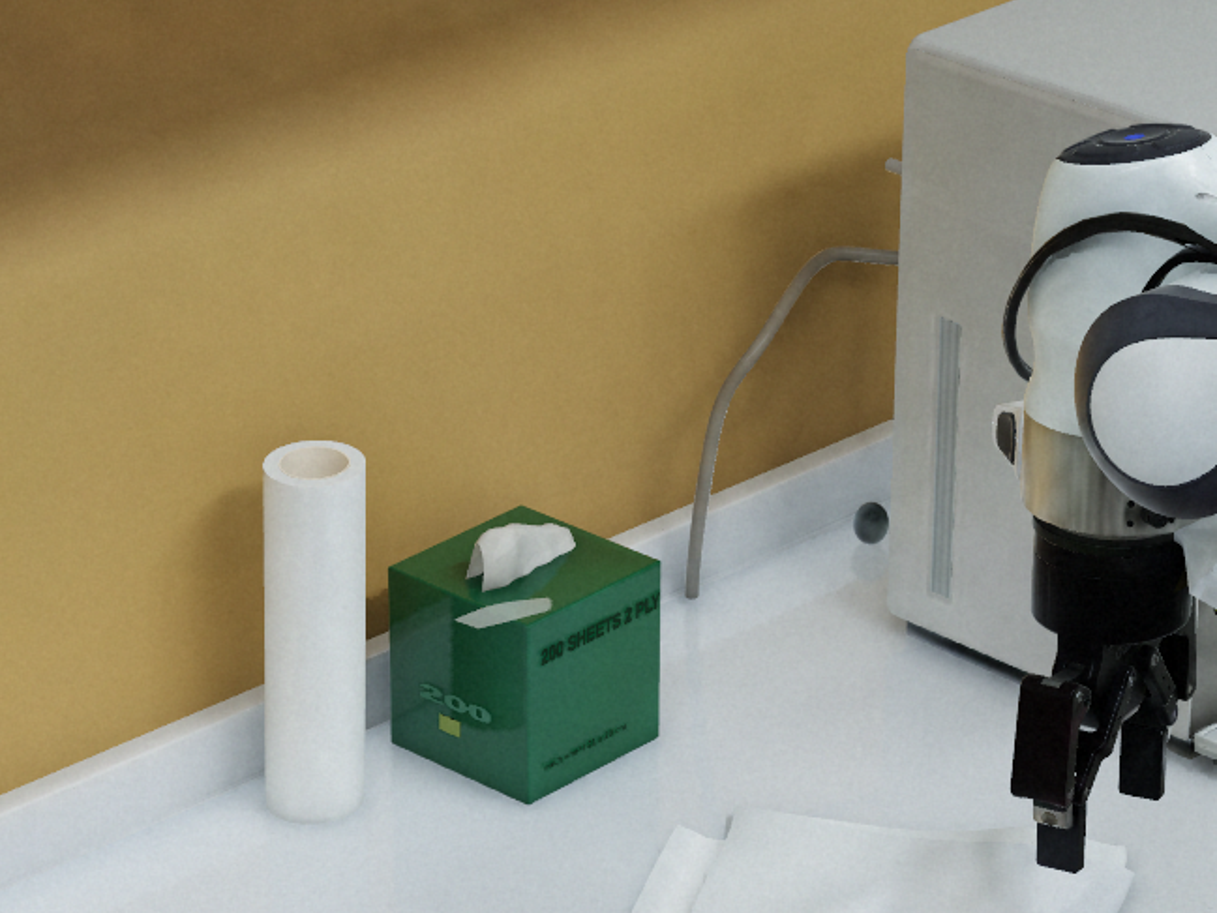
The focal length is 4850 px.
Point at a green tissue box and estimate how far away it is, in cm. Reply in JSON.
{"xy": [520, 664], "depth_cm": 277.0}
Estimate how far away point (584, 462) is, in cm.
296.8
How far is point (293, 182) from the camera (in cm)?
272.7
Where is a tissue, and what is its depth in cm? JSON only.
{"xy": [533, 542], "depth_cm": 281.6}
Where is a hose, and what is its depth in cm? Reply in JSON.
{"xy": [796, 289], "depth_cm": 296.2}
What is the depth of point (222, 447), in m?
2.76
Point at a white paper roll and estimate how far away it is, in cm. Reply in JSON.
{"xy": [334, 632], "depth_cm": 274.4}
